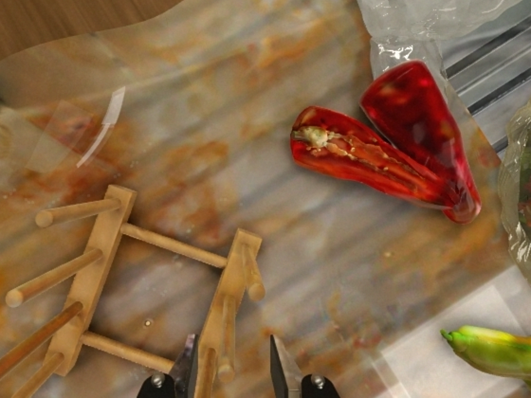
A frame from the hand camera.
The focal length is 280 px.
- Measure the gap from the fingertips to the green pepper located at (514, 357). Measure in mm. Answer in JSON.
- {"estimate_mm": 238}
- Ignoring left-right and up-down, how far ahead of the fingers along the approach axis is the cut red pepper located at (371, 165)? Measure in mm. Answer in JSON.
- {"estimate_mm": 84}
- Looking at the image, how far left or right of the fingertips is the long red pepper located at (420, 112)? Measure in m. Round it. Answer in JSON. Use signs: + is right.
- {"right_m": 0.14}
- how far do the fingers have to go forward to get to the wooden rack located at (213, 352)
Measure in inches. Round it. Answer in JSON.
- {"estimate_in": 3}
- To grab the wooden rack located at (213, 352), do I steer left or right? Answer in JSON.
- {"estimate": "left"}
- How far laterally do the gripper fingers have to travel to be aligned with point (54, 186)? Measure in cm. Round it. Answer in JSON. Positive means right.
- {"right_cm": -15}
